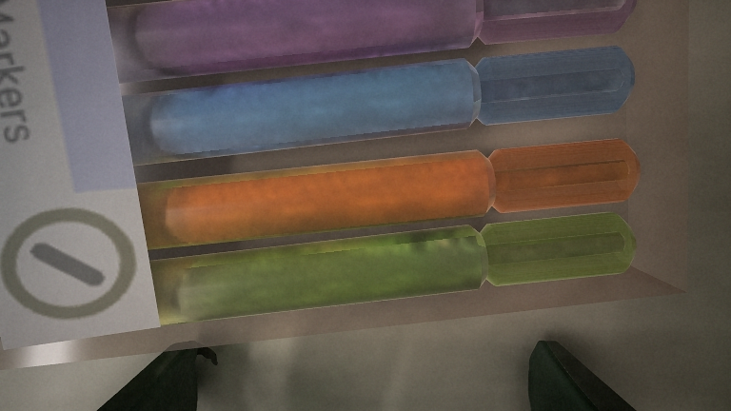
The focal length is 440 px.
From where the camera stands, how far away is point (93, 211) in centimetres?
7.8

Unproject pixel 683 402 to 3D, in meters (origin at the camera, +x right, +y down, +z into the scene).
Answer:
(0.078, 0.048, 0.108)

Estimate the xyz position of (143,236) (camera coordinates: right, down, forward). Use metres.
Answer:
(-0.040, 0.006, 0.079)

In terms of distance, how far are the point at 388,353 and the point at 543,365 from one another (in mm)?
34

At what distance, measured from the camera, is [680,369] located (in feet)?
0.348

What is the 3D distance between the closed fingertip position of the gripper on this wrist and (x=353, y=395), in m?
0.012

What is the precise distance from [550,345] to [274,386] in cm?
6.3

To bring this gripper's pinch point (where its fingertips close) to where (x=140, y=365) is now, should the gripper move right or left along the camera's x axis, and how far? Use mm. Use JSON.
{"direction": "left", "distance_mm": 51}

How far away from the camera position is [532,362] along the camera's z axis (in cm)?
10.0

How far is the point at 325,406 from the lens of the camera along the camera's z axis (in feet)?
0.346

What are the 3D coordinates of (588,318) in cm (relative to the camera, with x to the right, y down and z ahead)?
(5.2, 2.6, 10.4)

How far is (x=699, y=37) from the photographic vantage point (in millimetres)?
94

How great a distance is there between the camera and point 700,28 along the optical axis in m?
0.094

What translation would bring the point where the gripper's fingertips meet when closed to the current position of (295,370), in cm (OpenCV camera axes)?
(-1.5, 0.4, 0.4)

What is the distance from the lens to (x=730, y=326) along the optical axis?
105mm

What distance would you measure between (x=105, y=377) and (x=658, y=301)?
0.131 m

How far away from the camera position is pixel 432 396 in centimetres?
10.6

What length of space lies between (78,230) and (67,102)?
0.073ft

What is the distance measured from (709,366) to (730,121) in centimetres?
5.8

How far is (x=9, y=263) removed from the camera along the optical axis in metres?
0.079

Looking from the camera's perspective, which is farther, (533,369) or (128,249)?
(533,369)

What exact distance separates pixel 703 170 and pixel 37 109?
0.439 ft
